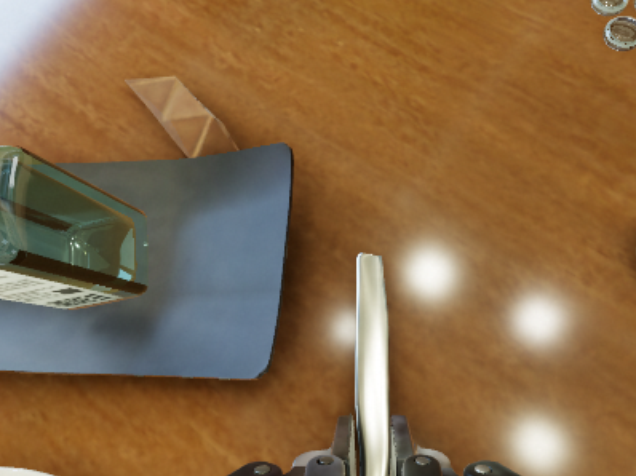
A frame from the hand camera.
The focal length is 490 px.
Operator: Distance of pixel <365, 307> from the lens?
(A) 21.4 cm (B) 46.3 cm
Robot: (A) 21.4 cm
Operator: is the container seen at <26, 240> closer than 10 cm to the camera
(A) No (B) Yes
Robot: (A) No
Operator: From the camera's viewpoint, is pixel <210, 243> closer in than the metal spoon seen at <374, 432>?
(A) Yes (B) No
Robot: (B) No
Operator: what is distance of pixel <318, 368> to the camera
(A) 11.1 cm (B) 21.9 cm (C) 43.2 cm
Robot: (B) 21.9 cm
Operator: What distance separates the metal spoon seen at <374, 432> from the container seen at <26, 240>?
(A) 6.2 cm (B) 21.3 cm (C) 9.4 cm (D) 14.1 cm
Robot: (D) 14.1 cm
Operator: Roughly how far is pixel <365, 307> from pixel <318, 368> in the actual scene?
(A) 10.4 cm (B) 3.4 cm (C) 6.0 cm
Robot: (B) 3.4 cm
